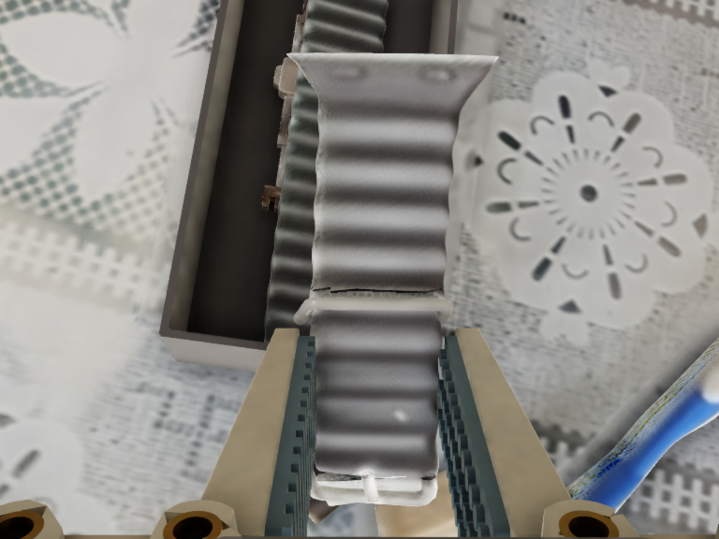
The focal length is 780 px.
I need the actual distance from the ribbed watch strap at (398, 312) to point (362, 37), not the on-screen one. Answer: Around 4.6 in.
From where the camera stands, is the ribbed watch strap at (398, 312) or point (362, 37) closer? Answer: The ribbed watch strap at (398, 312) is the nearer one.
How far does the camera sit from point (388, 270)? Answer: Somewhere near 5.4 in.
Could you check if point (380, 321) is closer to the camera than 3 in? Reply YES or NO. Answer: NO
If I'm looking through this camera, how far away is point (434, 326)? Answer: Roughly 5.5 in.
